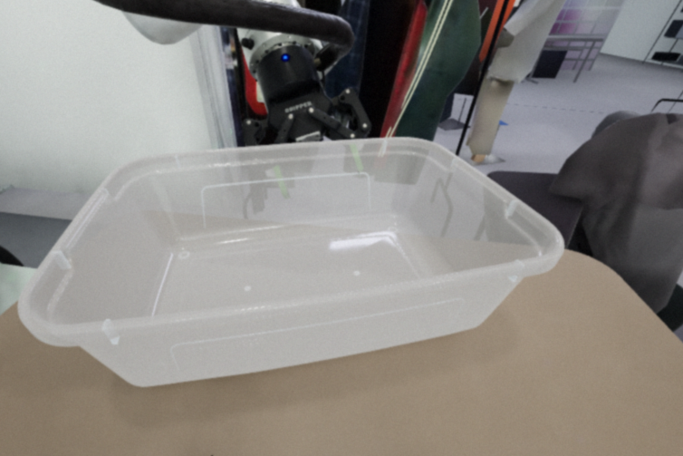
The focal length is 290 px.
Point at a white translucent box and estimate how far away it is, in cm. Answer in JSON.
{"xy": [161, 223], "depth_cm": 31.9}
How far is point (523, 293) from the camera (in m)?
0.291
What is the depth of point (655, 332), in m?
0.256
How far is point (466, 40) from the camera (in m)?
1.038
